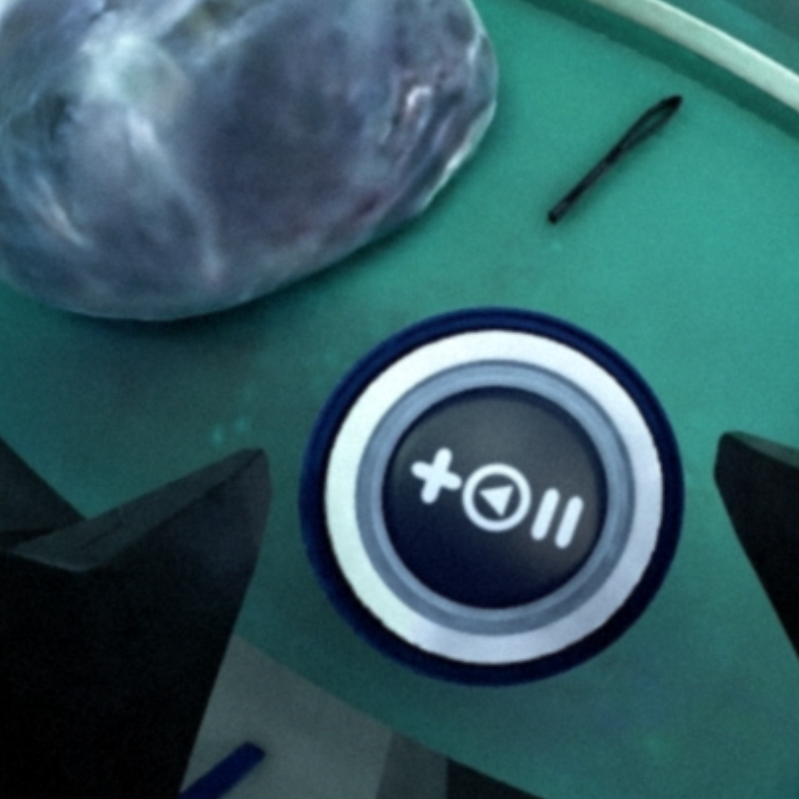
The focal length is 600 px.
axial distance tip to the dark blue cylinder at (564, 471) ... 1.1 centimetres
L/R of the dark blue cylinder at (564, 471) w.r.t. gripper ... Right
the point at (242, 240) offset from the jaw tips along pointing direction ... 9.1 centimetres
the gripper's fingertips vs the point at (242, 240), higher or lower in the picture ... Lower
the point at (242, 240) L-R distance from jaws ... Left by 7.6 centimetres
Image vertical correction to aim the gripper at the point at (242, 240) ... Up
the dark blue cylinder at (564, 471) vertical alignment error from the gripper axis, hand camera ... Down by 0.6 centimetres
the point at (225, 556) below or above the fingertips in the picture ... Below
